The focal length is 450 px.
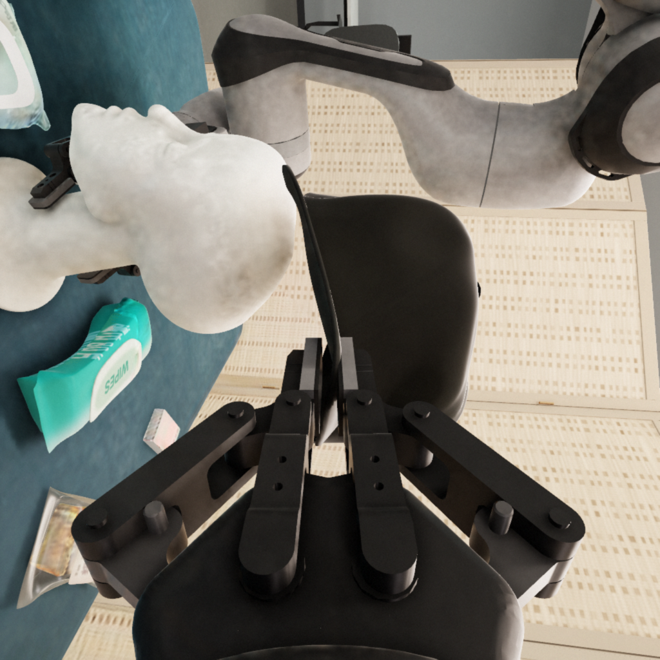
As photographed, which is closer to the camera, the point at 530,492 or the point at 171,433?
the point at 530,492

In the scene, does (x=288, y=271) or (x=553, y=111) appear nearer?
(x=553, y=111)

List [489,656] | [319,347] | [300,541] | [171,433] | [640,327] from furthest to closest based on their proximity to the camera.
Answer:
[640,327]
[171,433]
[319,347]
[300,541]
[489,656]

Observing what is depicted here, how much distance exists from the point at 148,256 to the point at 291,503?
315mm

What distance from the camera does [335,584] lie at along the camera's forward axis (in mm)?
99

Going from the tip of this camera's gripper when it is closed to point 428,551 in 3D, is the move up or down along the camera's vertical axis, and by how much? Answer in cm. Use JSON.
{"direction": "down", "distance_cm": 3.7}

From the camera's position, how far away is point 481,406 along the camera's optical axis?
3.440 feet

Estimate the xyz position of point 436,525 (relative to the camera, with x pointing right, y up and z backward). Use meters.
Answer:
(0.026, -0.048, -0.112)

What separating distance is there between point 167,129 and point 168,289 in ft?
0.424

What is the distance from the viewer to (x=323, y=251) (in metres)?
0.254

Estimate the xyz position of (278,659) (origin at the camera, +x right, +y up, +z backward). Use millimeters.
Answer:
(-7, -47, -65)

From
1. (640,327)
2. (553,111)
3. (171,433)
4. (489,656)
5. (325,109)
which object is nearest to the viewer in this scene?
(489,656)

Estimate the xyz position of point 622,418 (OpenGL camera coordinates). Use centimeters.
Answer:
(64.8, -19.7, -100.5)

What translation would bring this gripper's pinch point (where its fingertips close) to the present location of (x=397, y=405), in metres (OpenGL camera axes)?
(0.040, -0.030, -0.079)

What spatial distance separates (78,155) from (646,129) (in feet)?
1.457

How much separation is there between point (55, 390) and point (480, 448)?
0.434m

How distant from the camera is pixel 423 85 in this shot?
17.59 inches

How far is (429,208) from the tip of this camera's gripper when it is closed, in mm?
141

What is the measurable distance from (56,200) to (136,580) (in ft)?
1.281

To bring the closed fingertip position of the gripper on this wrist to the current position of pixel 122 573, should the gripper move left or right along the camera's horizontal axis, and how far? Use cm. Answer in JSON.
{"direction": "left", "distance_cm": 4.9}

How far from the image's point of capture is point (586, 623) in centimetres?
70.5

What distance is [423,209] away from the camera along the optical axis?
10.88 inches

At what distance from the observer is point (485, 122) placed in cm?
45.5

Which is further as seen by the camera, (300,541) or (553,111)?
(553,111)

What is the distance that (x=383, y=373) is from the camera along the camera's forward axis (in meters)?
0.254

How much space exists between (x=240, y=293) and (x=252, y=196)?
3.16 inches

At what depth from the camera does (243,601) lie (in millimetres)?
96
